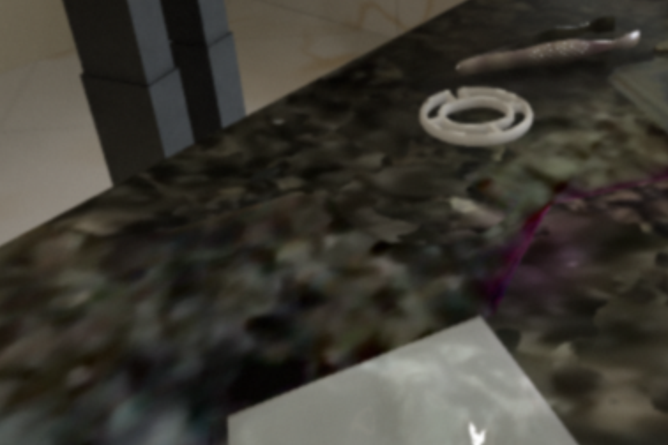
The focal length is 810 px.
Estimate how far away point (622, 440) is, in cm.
14.9
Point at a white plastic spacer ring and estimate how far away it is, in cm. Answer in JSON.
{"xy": [465, 136], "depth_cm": 23.1}
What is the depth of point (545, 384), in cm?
16.0
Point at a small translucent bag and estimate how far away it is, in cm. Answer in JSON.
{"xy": [463, 444], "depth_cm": 14.3}
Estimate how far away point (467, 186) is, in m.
0.218
